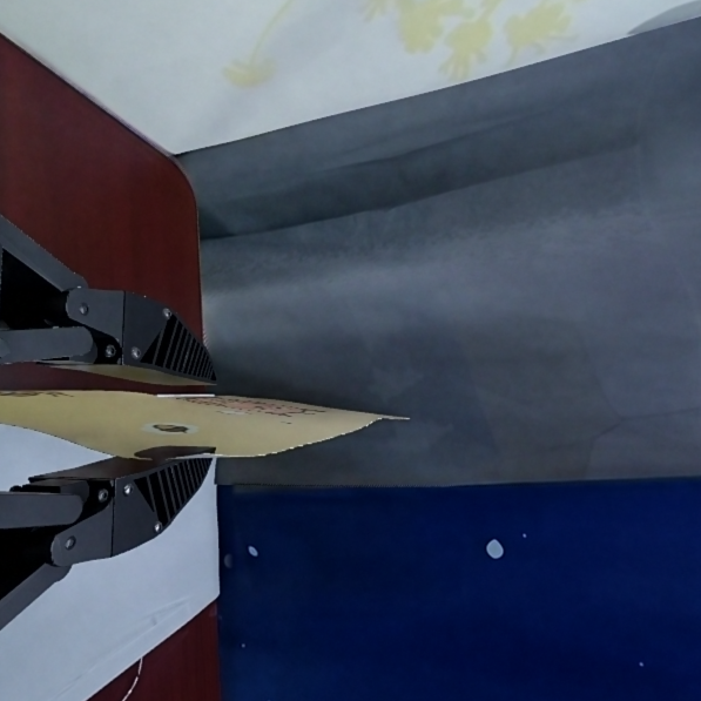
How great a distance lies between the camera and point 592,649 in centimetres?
36.2

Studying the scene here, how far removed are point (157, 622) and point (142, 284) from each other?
0.34m

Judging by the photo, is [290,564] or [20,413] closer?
[20,413]

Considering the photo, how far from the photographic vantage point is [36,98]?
0.34 meters

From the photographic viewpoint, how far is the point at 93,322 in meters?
0.11

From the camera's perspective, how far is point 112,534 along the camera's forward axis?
11.4 centimetres

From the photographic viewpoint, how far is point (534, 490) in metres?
0.39

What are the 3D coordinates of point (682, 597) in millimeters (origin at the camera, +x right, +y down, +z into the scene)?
(292, 219, 345)

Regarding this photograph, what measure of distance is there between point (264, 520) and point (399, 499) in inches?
6.53

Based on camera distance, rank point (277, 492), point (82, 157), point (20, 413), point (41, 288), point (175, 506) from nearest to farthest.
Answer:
point (41, 288)
point (175, 506)
point (20, 413)
point (82, 157)
point (277, 492)

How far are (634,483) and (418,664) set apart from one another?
28.3cm

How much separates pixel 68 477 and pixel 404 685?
453 mm

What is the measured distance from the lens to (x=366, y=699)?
0.42m

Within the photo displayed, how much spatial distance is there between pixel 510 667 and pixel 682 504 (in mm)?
224

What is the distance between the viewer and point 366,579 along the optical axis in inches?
16.89

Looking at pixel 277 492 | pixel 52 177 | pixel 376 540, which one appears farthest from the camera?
pixel 277 492

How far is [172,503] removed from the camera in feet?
0.47

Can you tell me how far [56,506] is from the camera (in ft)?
0.32

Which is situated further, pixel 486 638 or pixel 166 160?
pixel 166 160

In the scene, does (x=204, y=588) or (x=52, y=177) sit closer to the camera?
(x=52, y=177)

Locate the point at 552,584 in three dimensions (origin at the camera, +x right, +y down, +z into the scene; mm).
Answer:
(193, 225, 376)

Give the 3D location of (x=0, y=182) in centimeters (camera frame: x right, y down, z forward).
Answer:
(-25.1, -11.8, 30.6)

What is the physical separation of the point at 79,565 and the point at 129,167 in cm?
36.9
